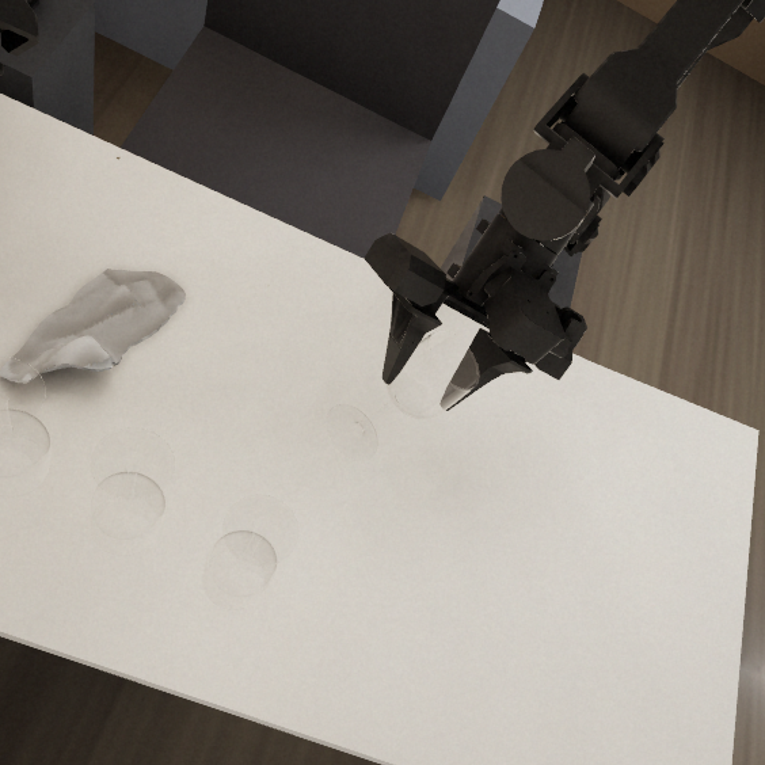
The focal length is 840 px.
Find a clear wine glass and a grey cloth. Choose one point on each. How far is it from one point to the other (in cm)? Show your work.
Clear wine glass: at (418, 385), depth ≈ 64.7 cm
Grey cloth: at (132, 304), depth ≈ 77.0 cm
Difference in the image plane ≈ 28.1 cm
Depth difference = 77.0 − 64.7 = 12.3 cm
Distance = √(difference in the image plane² + depth difference²) = √(28.1² + 12.3²) = 30.7 cm
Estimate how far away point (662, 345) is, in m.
2.067
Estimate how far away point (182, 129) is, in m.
1.229
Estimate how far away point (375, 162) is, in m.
1.346
